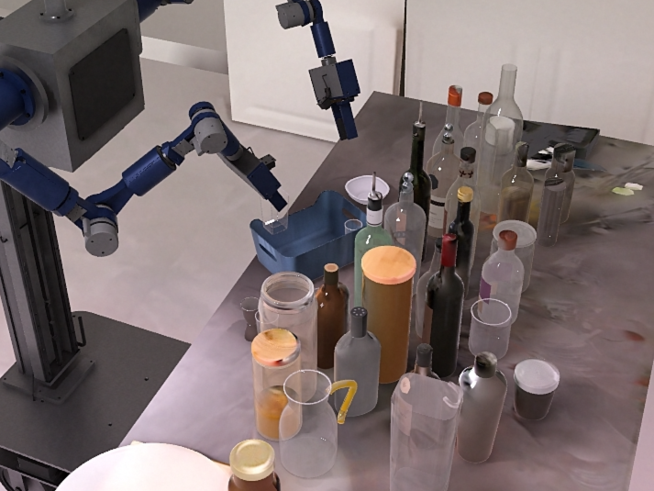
Which one's nearer, the spot at (62, 467) or the clear pitcher seen at (304, 445)? Answer: The clear pitcher seen at (304, 445).
Give me the depth of the white lidded jar seen at (527, 390). Report lengths in m. Answer: 1.93 m.
Calculate the distance from the spot at (72, 371) to the white lidded jar seen at (527, 390). Report lengths in m. Answer: 1.37 m.
Tell me the distance between the camera and the grey bottle seen at (471, 434). Report lengths in m. Answer: 1.85 m.
distance camera the spot at (32, 351)
Report lengths in m. Answer: 2.66 m.
Estimate the distance between the camera and the spot at (72, 371). Report lengths in m. Answer: 2.81 m.
Which is further off, the spot at (257, 490) or the spot at (326, 43)? Answer: The spot at (326, 43).
If I drew a straight line from the grey bottle seen at (471, 434) to the clear pitcher seen at (304, 445), how long would it be in m? Answer: 0.30 m.
